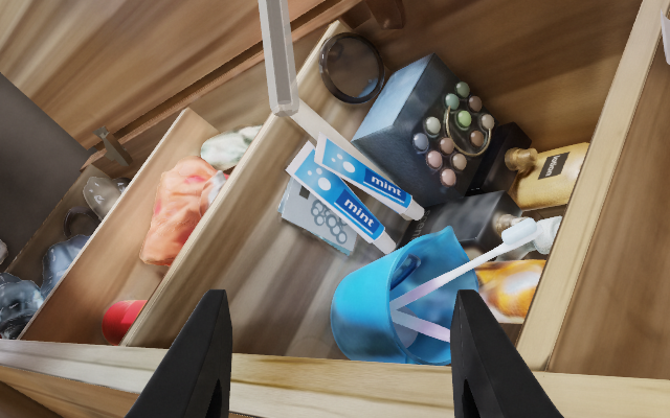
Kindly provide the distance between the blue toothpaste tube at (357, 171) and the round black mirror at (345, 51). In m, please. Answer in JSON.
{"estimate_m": 0.121}

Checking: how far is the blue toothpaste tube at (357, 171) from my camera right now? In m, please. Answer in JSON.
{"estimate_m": 0.676}

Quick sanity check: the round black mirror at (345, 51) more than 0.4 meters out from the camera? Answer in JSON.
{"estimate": true}

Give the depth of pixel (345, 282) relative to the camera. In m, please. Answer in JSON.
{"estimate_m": 0.655}

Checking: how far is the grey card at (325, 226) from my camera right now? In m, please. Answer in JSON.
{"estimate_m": 0.668}

